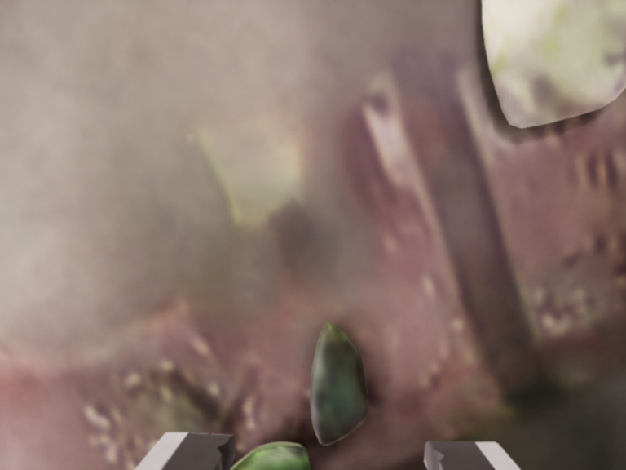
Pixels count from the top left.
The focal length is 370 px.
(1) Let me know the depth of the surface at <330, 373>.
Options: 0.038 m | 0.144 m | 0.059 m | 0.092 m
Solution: 0.144 m
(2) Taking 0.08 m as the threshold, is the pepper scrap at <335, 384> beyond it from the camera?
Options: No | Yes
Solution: Yes
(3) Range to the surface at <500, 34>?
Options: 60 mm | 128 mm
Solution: 128 mm
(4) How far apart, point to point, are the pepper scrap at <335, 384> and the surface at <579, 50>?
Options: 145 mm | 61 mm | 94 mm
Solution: 145 mm
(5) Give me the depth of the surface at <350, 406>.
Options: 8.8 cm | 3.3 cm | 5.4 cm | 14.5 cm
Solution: 14.5 cm
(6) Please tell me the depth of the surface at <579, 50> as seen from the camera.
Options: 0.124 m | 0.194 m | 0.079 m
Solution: 0.124 m
